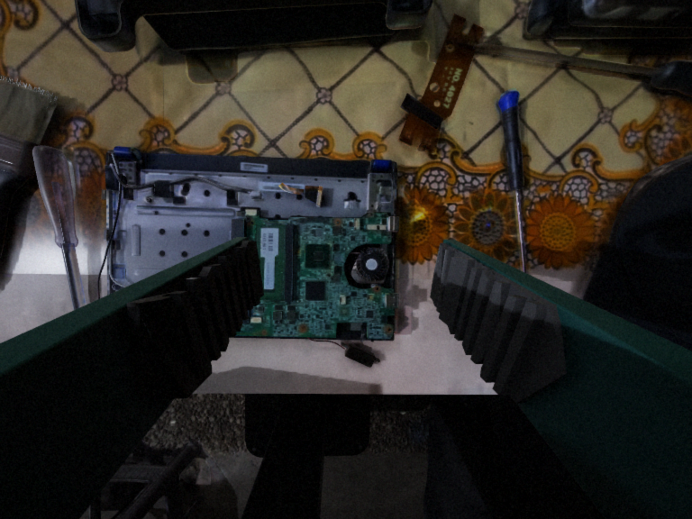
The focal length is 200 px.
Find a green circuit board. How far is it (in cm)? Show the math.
Position in the image: (296, 252)
Opposite edges: (313, 337), (316, 217)
Size in pixels = √((316 − 313)² + (337 − 217)²) = 120 px
Physical size ≈ 11.4 cm
Distance = focal length × physical size ÷ size in pixels = 200 × 11.4 ÷ 120 = 19.0 cm
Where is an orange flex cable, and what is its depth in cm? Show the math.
Position in the image: (423, 112)
Opposite edges: (410, 146), (465, 18)
Size in pixels = √((465 − 410)² + (146 − 18)²) = 139 px
Physical size ≈ 13.9 cm
Distance = focal length × physical size ÷ size in pixels = 200 × 13.9 ÷ 139 = 20.0 cm
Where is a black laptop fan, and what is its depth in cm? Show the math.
Position in the image: (368, 271)
Opposite edges: (368, 246), (368, 283)
Size in pixels = 283 − 246 = 37 px
Physical size ≈ 3.6 cm
Distance = focal length × physical size ÷ size in pixels = 200 × 3.6 ÷ 37 = 19.5 cm
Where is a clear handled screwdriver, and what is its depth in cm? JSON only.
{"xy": [62, 210], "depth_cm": 18.5}
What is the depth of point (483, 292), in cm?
4.8
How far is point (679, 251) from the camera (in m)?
0.20
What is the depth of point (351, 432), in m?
0.77
